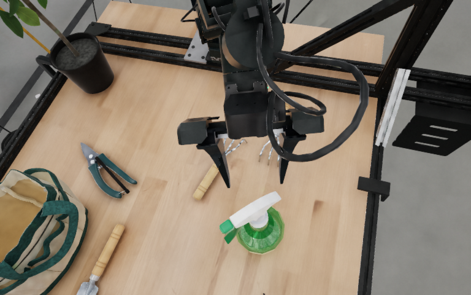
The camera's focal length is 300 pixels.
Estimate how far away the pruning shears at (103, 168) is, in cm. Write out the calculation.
Physical size ≈ 4.9 cm
Endpoints: (94, 180), (110, 160)
Size in pixels = sqrt((110 - 94)^2 + (180 - 160)^2) = 26 px
Distance from the camera = focal length * physical size / size in pixels = 300 * 4.9 / 26 = 56.5 cm
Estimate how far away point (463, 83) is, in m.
0.601
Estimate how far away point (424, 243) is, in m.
1.302
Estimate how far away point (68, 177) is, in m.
0.613
